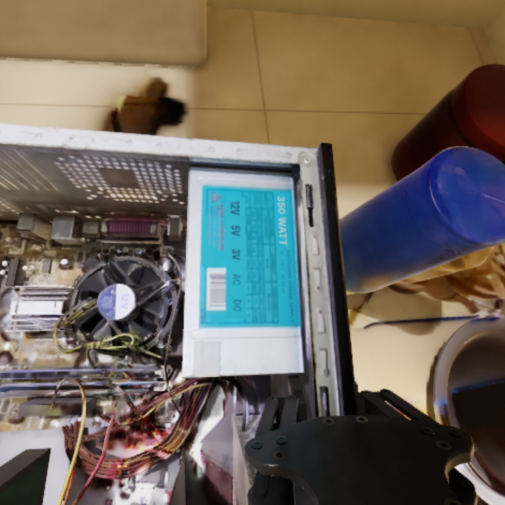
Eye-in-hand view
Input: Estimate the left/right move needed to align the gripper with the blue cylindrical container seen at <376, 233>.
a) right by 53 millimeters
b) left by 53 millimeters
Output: a
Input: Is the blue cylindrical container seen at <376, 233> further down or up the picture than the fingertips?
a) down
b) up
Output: b
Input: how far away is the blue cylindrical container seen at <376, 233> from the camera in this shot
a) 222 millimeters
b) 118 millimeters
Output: a
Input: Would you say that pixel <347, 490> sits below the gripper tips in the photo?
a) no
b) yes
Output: b
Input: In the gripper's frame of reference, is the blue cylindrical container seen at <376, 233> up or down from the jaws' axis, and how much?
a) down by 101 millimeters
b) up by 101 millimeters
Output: b
